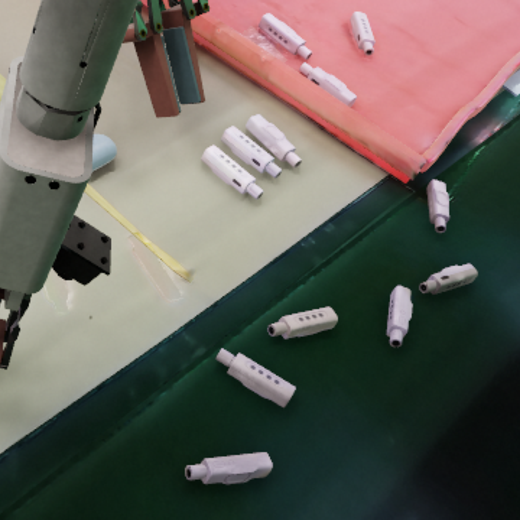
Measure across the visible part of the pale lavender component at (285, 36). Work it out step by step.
Real size ≈ 5.9 cm
Edge pixels: (261, 17), (310, 56)
Size in pixels = √((310 - 261)² + (56 - 17)²) = 63 px
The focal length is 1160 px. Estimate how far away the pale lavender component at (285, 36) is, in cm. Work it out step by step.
Depth = focal length · real size / size in pixels = 1160 · 5.9 / 63 = 108.6 cm
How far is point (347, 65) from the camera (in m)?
1.08
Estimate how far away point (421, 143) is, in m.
1.02
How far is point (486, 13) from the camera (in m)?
1.24
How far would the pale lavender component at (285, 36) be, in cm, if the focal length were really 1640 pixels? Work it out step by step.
Depth = focal length · real size / size in pixels = 1640 · 5.9 / 63 = 153.6 cm
